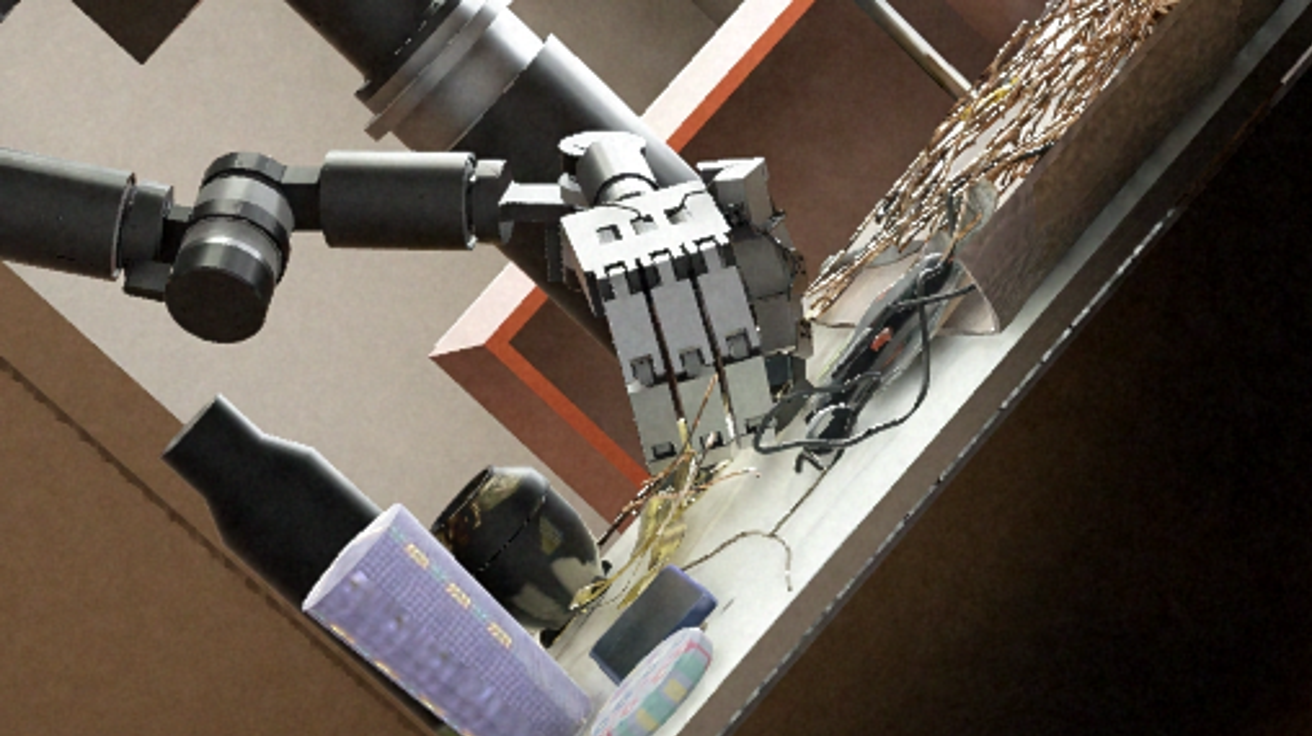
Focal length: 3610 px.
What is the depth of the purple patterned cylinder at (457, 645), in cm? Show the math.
Actual span ≈ 7.9 cm
Edge pixels: (409, 694), (499, 604)
Apparent span = √((499 − 409)² + (694 − 604)²) = 127 px
Distance from the camera = focal length × actual span ÷ apparent span = 3610 × 7.9 ÷ 127 = 224.6 cm
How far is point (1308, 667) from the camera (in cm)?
215.7
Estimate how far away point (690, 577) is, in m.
2.278
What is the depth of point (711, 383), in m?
2.324
